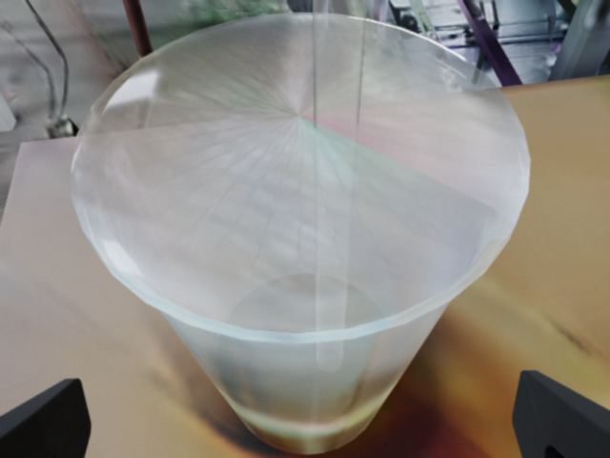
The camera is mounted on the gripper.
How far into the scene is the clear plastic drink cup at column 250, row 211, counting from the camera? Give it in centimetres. Somewhere near 10 cm.
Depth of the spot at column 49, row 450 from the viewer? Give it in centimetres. It's 9 cm away.
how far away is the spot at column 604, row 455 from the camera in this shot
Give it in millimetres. Approximately 81 mm.
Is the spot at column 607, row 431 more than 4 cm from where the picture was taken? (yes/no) Yes
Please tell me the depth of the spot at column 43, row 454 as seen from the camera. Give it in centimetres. It's 9 cm away.
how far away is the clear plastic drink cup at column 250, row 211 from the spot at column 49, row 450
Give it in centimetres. Estimated: 6 cm.
